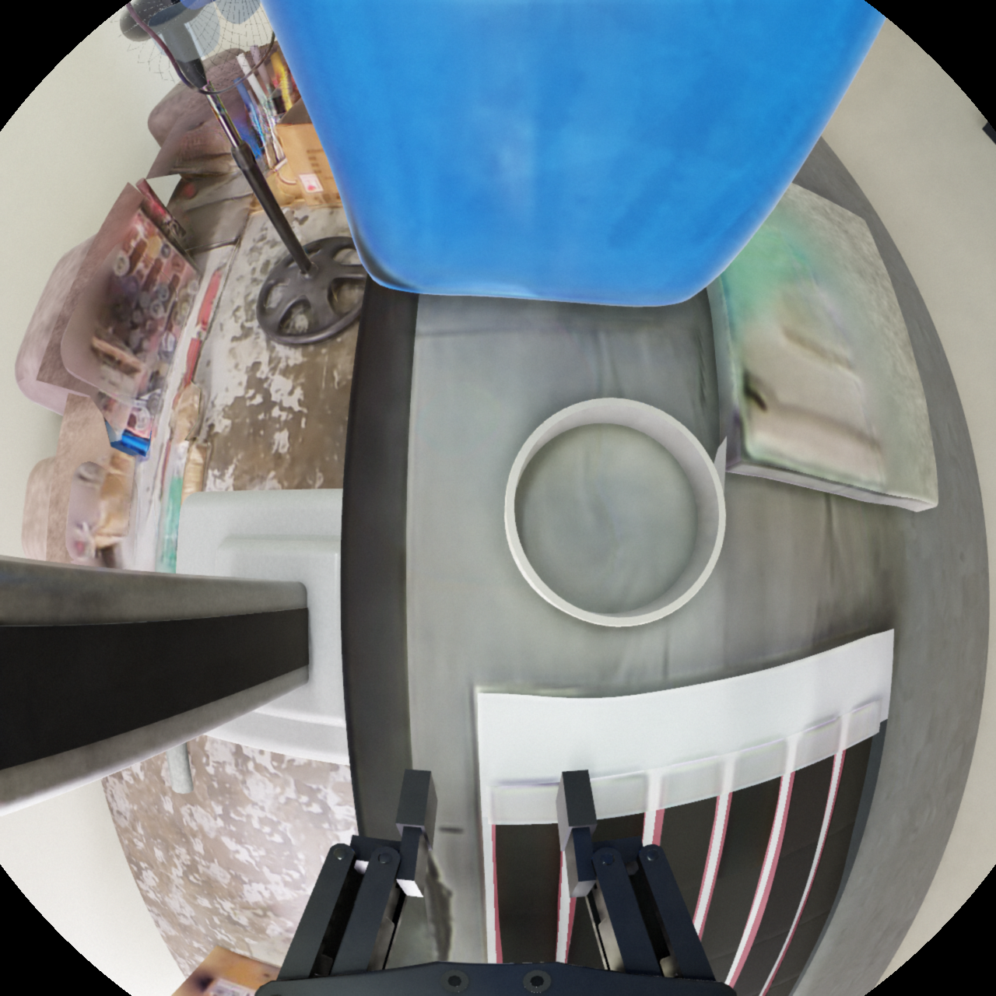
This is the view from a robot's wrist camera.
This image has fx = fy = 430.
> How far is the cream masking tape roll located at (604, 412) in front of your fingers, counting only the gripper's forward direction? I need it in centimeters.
approx. 10.0 centimeters
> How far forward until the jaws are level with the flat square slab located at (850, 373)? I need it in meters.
approx. 0.108 meters
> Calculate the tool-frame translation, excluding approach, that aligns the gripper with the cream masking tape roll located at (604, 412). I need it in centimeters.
right 4.2 centimeters, up 8.1 centimeters
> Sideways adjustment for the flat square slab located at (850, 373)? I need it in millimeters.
right 178 millimeters
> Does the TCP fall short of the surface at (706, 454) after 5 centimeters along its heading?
yes
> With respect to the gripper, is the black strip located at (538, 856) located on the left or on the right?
right
